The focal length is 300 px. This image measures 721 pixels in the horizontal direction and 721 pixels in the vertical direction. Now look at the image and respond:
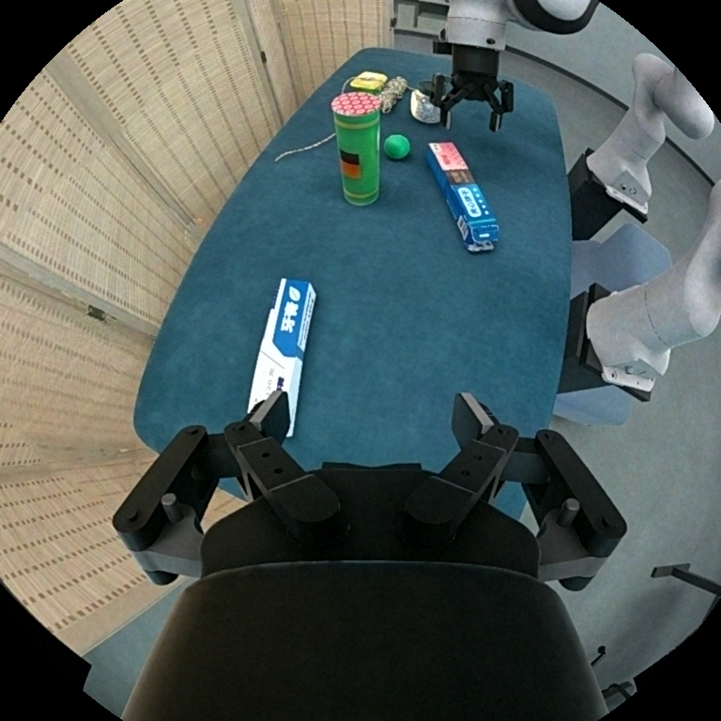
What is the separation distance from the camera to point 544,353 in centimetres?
43.3

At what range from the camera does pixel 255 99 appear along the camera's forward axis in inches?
24.51

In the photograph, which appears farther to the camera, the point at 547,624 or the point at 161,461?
the point at 161,461

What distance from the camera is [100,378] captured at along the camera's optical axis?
462 millimetres

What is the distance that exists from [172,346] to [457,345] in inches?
19.21

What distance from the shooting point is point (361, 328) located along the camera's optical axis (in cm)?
45.2

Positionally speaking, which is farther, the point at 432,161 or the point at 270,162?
the point at 270,162

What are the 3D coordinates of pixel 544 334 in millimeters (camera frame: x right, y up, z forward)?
(312, 44, 439)

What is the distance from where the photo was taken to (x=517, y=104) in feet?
1.86

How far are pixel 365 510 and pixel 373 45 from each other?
1366mm

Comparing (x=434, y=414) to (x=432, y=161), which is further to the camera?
(x=432, y=161)

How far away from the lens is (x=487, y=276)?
0.46m

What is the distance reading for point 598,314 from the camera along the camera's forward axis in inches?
15.64

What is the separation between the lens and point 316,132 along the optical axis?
544 mm

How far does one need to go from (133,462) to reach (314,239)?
88.8cm

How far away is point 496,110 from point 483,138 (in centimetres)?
22.2

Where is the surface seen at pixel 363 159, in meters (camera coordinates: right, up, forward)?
(0.005, 0.306, 0.381)
